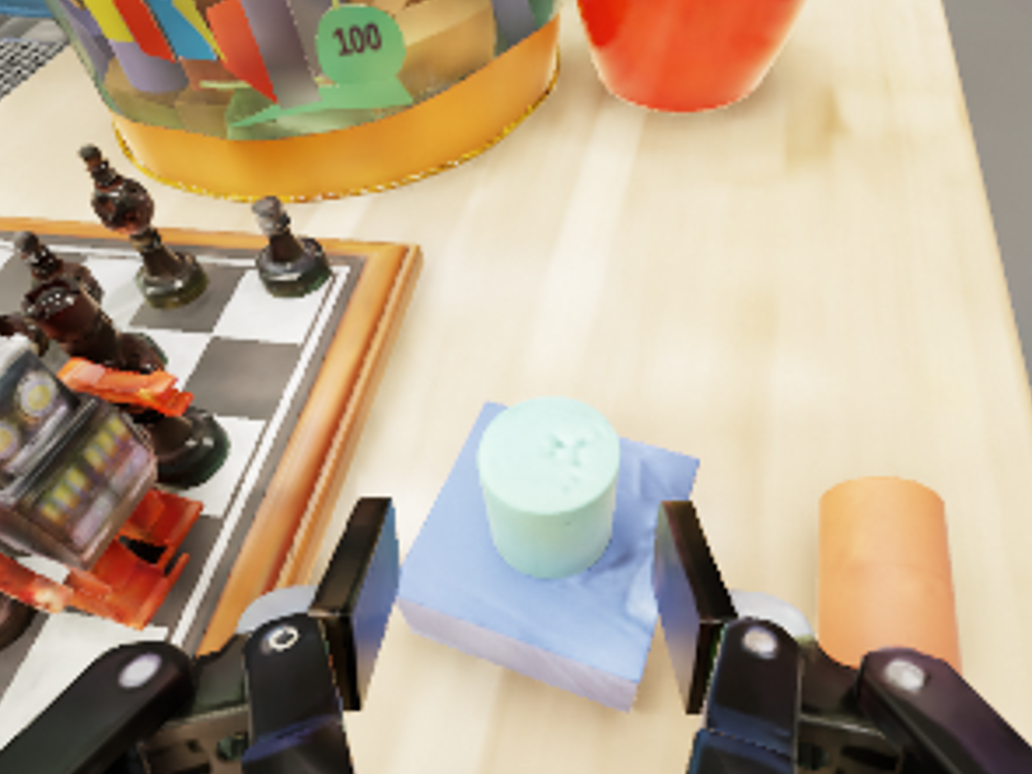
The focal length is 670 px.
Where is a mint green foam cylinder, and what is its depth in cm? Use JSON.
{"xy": [561, 474], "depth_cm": 16.8}
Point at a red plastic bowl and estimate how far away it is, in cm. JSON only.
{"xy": [704, 22], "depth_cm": 33.3}
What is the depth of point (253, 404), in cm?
25.6
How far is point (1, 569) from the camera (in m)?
0.167
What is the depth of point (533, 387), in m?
0.280
